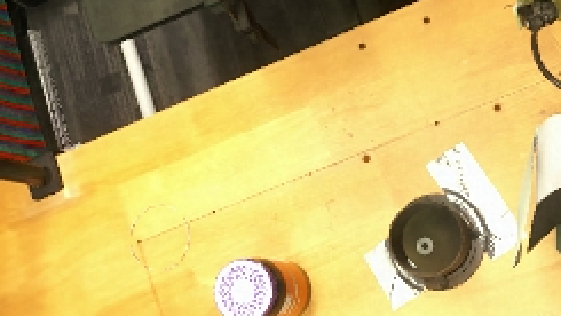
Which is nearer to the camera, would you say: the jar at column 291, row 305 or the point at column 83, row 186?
the jar at column 291, row 305

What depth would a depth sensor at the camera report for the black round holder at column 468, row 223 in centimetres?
about 108.5cm

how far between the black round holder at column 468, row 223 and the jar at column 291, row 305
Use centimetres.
about 21.1cm

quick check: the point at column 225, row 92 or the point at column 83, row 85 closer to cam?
the point at column 225, row 92

